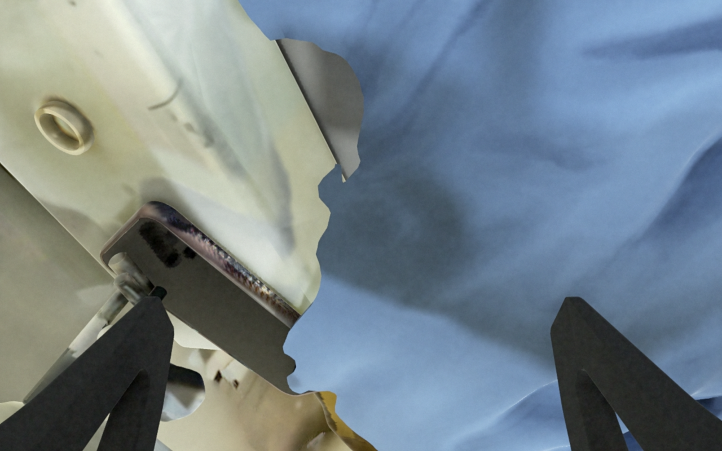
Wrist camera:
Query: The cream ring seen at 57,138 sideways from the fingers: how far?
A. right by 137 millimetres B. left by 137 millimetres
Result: B
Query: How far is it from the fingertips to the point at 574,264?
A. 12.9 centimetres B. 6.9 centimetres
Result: B
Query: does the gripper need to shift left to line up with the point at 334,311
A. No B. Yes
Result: B
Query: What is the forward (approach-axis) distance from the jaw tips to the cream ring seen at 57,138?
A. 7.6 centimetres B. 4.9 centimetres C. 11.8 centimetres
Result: C
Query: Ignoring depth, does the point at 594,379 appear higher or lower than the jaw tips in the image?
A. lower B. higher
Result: A
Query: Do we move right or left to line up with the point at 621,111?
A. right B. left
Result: A
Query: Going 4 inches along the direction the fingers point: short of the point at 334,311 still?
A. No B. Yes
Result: A
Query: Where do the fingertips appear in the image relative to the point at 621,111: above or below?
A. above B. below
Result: B
